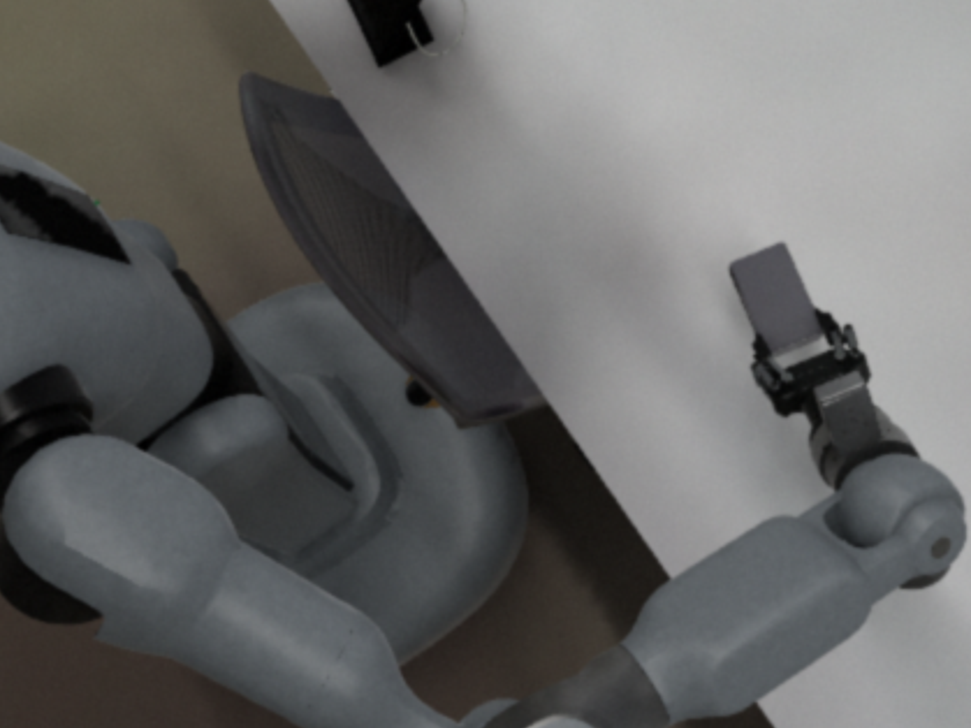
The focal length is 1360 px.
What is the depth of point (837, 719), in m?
1.334
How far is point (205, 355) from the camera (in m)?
1.203
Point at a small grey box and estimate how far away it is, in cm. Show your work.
Location: (793, 325)
Edges: (755, 252), (797, 349)
Size in pixels = √((797 - 755)² + (349 - 252)²) = 106 px
Actual size ≈ 10.3 cm
Distance from the camera = focal length × actual size / size in pixels = 1360 × 10.3 / 106 = 132.2 cm
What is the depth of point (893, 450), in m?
1.108
